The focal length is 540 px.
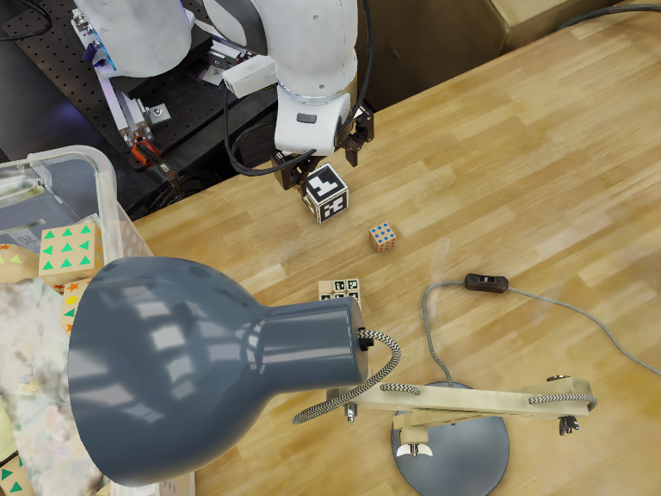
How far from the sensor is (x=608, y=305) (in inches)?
29.81

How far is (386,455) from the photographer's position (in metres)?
0.684

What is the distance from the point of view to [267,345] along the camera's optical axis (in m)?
0.323

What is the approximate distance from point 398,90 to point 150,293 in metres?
1.348

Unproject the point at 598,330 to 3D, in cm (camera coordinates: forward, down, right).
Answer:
(74.3, 11.4, 37.2)

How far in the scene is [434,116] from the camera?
0.912 m

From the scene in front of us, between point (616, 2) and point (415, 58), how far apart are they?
444 mm

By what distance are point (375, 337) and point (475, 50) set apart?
88.6 cm

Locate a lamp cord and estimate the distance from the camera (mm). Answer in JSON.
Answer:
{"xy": [423, 302], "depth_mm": 756}

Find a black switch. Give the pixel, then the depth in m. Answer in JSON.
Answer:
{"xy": [500, 288], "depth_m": 0.757}

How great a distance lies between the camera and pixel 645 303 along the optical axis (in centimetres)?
75.6

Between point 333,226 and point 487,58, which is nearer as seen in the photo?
point 333,226

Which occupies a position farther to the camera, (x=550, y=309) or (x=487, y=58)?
(x=487, y=58)

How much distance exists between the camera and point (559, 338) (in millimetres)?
739

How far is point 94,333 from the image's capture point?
30.1 cm

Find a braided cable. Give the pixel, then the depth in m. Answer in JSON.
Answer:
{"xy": [397, 356], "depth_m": 0.338}

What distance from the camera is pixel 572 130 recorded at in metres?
0.888

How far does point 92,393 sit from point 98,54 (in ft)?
2.478

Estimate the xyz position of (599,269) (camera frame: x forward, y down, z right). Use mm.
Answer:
(781, 31, 392)

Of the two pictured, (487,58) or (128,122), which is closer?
(128,122)
